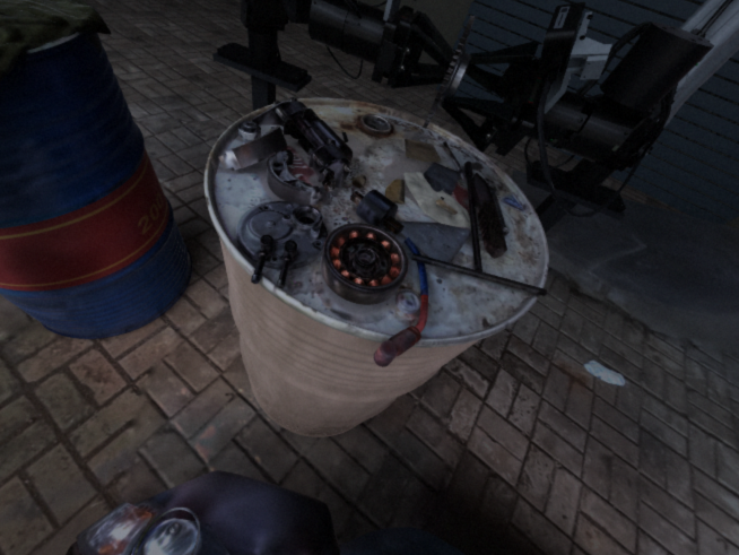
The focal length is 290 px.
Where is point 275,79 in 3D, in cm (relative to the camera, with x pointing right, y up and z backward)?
(-21.7, 44.6, -63.2)

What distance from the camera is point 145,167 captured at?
0.814 metres

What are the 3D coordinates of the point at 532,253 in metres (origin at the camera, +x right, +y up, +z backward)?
(0.264, 0.041, -0.507)

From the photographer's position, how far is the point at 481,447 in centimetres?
116.2

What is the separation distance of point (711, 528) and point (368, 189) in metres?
1.823

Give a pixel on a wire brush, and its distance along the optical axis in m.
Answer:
(483, 191), 0.553 m

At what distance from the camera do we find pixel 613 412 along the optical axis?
1.423m

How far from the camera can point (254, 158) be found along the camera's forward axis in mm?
412

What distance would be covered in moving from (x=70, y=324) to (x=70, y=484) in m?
0.474

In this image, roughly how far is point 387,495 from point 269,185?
1.031 m

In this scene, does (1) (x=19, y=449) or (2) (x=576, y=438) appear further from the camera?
(2) (x=576, y=438)

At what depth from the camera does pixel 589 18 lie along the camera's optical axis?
0.284 meters

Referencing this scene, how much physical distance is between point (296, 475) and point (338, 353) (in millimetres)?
787

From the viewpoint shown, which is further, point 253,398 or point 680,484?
point 680,484

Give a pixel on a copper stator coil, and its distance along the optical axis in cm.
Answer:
(368, 269), 36.3 cm

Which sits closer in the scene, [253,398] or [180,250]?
[253,398]

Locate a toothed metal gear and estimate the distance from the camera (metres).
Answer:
(460, 63), 0.341 metres

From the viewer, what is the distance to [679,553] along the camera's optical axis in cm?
114.4

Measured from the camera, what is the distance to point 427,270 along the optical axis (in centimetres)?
42.1

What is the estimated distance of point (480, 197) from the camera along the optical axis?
540mm
